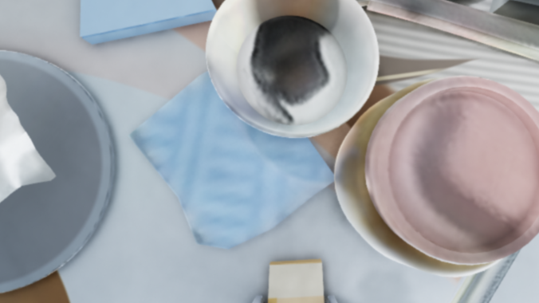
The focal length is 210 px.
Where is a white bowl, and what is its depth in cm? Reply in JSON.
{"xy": [308, 36], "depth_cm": 15.8}
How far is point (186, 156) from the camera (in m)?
0.174
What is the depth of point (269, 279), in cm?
16.6
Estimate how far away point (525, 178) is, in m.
0.110
